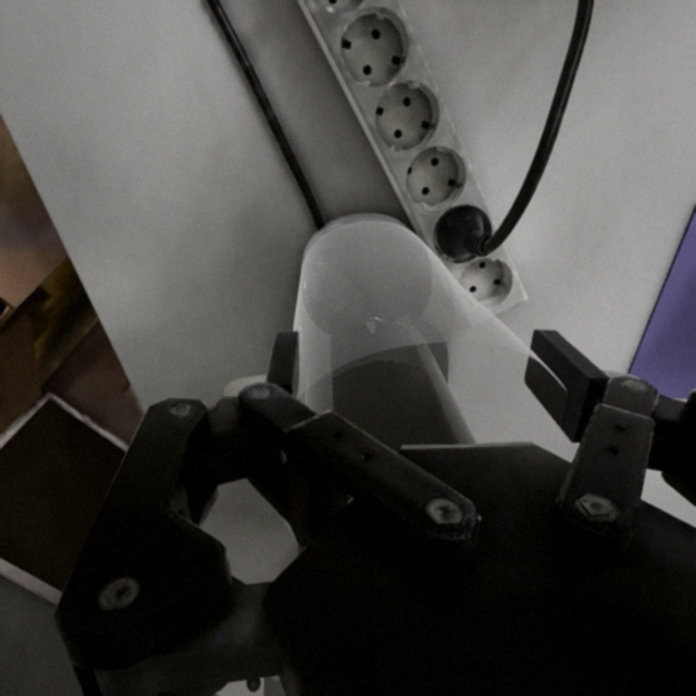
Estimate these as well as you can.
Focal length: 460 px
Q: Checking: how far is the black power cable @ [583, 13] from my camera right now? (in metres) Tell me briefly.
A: I'd estimate 0.213 meters.
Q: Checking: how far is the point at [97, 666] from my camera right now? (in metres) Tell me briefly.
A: I'd estimate 0.065 meters.
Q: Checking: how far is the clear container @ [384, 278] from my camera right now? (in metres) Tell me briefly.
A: I'd estimate 0.190 meters.
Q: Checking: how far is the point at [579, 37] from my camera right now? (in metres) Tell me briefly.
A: I'd estimate 0.214 meters.
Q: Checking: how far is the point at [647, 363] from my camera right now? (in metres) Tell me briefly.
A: I'd estimate 0.410 meters.
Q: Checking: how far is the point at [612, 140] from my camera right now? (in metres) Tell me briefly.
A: I'd estimate 0.330 meters.
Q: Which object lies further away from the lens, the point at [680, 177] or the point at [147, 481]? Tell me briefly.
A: The point at [680, 177] lies farther out.
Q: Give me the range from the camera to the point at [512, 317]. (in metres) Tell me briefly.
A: It's 0.385 meters away.
